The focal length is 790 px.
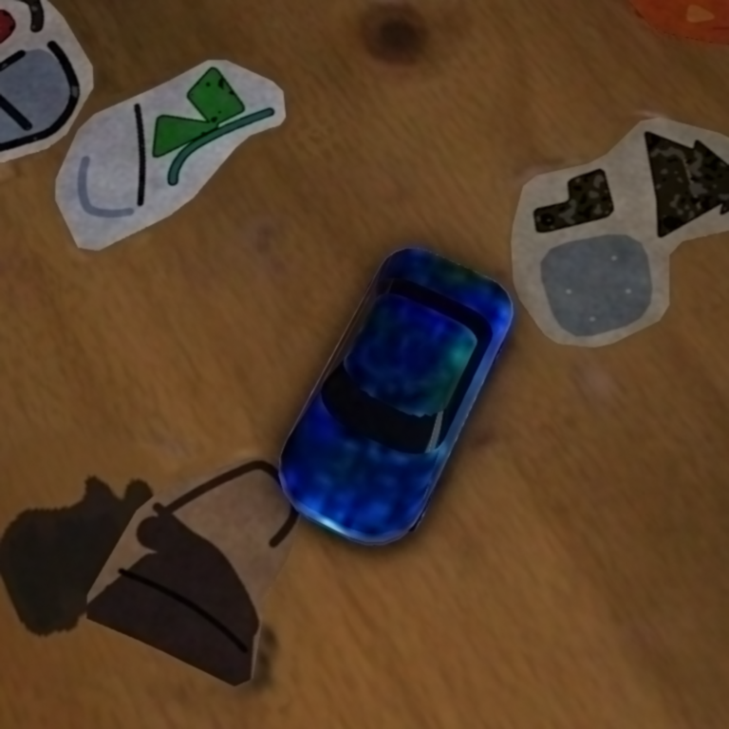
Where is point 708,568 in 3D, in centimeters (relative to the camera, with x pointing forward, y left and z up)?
(16.7, -7.3, -4.3)

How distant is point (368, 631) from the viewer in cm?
16.5

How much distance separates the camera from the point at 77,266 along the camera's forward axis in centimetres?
19.6

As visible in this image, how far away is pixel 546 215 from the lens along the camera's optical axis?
0.20 metres

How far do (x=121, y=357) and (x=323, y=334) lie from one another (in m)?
0.05

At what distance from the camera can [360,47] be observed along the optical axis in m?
0.21

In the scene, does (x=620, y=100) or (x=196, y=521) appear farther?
(x=620, y=100)

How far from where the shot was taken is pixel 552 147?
0.662ft

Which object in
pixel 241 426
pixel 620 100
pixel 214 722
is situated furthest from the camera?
pixel 620 100

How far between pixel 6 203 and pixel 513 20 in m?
0.14

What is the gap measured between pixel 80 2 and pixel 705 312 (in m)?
0.19

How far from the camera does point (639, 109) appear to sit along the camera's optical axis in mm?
204

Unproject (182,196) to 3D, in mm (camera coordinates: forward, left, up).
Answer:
(201, 46, 43)

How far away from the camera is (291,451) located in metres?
0.16

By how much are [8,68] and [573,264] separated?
0.16 m

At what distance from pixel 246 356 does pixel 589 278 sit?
0.09 m

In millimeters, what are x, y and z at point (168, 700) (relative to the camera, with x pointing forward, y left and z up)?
(162, 40, -69)

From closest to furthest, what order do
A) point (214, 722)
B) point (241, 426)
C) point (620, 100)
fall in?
point (214, 722) < point (241, 426) < point (620, 100)

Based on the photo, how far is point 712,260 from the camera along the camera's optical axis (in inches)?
7.48

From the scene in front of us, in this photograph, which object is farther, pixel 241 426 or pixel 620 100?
pixel 620 100

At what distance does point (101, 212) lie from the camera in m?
0.20

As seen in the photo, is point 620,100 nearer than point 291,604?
No

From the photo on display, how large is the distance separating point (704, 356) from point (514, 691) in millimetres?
87
